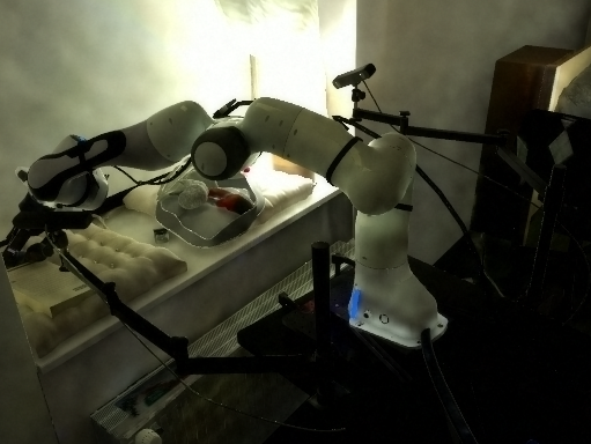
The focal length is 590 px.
Looking through the camera, the multicoloured clothing at (229, 201) is about 1.7 metres away.
Seen from the camera, the white cushion at (273, 190) lies at a depth of 1.9 metres.
Between point (34, 138) and point (252, 73), the lens is nearest to point (34, 138).
